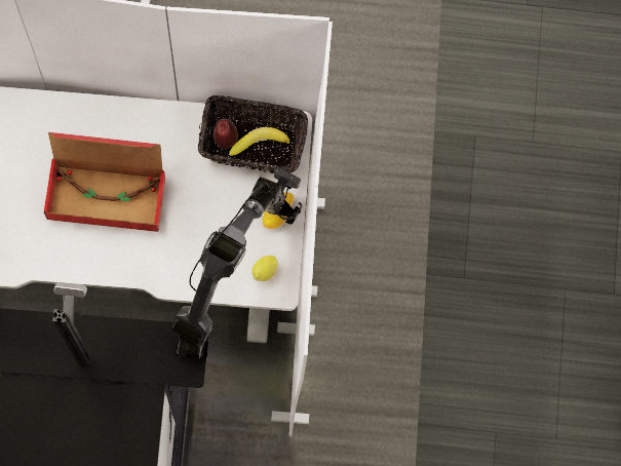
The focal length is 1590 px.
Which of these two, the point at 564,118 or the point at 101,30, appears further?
the point at 564,118

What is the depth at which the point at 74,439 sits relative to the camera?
433.9 centimetres

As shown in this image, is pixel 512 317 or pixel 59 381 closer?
pixel 59 381

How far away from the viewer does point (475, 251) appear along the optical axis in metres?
5.30

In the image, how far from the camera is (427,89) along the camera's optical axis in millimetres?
5446

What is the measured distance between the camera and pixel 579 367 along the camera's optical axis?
521.0cm

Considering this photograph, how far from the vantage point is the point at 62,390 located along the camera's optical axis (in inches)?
172.17

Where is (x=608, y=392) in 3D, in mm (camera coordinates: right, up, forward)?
(970, -520, 5192)

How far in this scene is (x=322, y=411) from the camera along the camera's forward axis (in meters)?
5.14

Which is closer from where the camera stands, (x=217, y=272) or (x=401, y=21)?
(x=217, y=272)

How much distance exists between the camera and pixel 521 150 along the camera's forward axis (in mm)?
5402

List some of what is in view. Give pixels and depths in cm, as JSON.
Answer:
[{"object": "twig", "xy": [65, 176], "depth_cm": 451.7}, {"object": "yellow banana", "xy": [275, 133], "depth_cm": 455.6}, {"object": "dark red apple", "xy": [223, 133], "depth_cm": 450.0}, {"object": "red box", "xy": [71, 153], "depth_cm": 443.7}, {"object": "yellow lemon", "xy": [263, 266], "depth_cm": 443.3}]

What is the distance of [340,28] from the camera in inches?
216.34

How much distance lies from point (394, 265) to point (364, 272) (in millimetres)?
102

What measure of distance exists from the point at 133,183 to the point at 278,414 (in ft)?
3.28

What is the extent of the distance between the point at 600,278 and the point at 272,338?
1.11m

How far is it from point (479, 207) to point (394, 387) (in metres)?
0.68

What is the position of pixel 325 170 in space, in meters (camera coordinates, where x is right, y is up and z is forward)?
(0.052, 0.209, 5.357)
